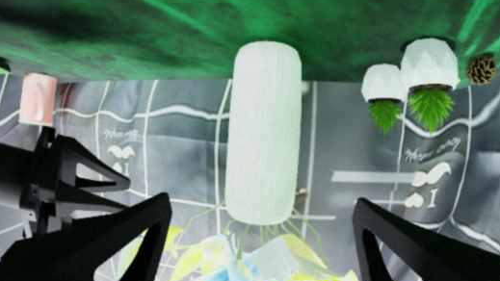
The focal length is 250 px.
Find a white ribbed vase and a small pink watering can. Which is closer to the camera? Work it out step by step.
White ribbed vase: at (274, 181), depth ≈ 21.8 cm
Small pink watering can: at (40, 89), depth ≈ 40.9 cm
Compare the depths: 21.8 < 40.9
Closer: white ribbed vase
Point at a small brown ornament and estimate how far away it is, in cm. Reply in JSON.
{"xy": [475, 71], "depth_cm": 17.6}
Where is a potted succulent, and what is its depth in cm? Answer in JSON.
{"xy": [429, 87], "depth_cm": 17.6}
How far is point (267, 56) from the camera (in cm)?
22.8
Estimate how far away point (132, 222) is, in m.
0.075
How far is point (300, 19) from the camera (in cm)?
18.5
